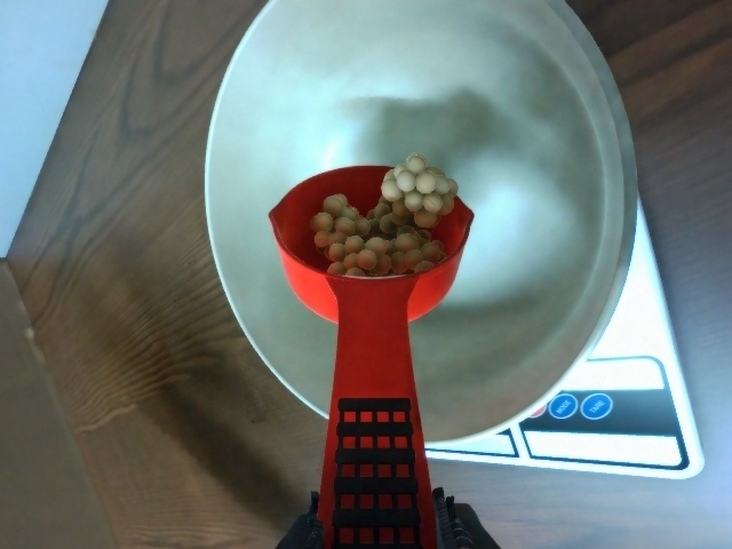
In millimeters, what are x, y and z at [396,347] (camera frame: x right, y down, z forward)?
(7, 17, 96)

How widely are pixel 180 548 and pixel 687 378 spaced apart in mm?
617

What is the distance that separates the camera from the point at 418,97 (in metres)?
0.182

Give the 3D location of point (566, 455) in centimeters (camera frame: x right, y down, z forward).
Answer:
(10.1, 9.1, 20.4)

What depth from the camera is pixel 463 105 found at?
6.79 inches

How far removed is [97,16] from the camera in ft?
1.299

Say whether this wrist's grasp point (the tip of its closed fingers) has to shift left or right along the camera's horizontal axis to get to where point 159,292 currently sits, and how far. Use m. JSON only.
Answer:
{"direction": "left", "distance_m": 0.226}

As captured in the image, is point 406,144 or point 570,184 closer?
point 570,184

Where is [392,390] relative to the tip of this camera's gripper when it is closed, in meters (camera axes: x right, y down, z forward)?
(0.003, -0.028, 0.005)

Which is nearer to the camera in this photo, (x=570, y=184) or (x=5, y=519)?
(x=570, y=184)

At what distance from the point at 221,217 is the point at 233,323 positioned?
20.1 centimetres

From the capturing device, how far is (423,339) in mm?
197

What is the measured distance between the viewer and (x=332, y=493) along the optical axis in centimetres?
7.3

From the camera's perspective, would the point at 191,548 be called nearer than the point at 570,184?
No

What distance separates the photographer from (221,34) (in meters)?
0.309

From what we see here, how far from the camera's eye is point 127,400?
0.543 m

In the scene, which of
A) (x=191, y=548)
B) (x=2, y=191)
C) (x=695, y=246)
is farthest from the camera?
(x=2, y=191)

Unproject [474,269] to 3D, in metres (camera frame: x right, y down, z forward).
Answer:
(0.050, -0.002, 0.186)

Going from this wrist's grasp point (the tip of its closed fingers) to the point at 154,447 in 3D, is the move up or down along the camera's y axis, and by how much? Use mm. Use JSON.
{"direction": "down", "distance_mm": 170}

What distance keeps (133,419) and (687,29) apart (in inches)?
25.68

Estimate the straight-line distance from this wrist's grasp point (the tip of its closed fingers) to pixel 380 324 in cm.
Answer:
4.5

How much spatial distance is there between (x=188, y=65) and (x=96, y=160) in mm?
206

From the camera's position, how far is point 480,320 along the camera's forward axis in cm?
18.3

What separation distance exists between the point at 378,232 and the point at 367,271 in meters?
0.018

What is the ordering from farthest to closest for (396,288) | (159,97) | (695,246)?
(159,97) → (695,246) → (396,288)

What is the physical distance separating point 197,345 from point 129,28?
307 millimetres

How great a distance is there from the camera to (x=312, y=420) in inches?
13.17
